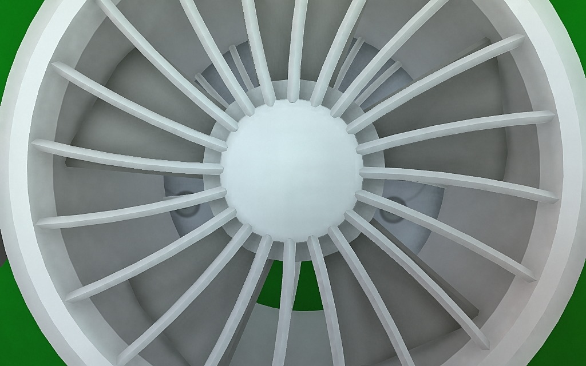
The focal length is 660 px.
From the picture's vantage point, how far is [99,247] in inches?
2.89

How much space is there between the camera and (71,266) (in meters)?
0.064

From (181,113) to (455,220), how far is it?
4.4cm

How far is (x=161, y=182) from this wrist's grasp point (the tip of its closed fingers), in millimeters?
39

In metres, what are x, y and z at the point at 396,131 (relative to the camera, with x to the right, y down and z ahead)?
(0.011, -0.005, 0.070)

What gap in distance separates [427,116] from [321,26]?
0.015 meters

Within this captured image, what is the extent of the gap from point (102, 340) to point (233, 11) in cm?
4.8

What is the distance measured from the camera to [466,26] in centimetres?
6.9

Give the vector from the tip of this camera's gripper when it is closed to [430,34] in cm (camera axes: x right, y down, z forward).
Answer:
(1.6, -1.6, 0.4)

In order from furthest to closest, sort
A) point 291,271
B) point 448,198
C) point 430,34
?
point 448,198
point 430,34
point 291,271

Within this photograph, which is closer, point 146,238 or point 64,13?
point 64,13

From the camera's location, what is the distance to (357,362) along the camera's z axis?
0.247 feet

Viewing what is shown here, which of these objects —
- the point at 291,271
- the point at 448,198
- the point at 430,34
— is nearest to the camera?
the point at 291,271

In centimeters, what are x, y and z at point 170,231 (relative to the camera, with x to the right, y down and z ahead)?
(-2.0, 0.8, 10.6)

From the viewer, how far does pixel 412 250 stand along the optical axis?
0.376 ft

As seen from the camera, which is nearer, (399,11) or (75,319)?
(75,319)

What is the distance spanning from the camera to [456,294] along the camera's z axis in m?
0.066

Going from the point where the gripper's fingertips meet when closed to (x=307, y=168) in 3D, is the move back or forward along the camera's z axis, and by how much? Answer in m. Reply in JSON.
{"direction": "back", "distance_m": 0.019}

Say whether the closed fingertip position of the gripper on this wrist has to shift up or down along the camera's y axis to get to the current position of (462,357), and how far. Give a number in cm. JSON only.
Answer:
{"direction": "down", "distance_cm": 1.8}

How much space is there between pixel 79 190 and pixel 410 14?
4.4 centimetres

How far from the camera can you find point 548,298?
0.190ft

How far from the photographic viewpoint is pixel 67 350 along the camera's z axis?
6.0cm

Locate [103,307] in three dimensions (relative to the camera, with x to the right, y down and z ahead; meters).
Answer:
(-0.019, 0.013, 0.066)

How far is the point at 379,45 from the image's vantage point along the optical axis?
105mm

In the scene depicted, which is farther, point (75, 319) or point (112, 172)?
point (112, 172)

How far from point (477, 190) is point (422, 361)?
0.092ft
